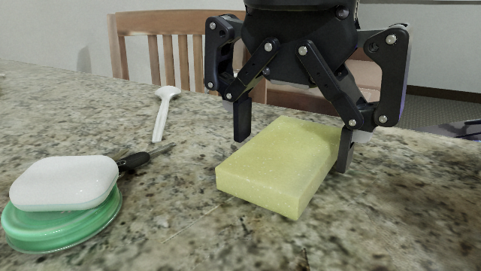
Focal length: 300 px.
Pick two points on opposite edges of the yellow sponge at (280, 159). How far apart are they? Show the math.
Actual span ≈ 7.0 cm
Opposite edges: (243, 144), (325, 177)
Apparent span = sqrt((325 - 243)^2 + (177 - 144)^2) = 88 px
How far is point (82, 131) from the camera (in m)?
0.328
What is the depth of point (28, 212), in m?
0.189
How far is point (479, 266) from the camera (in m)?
0.165
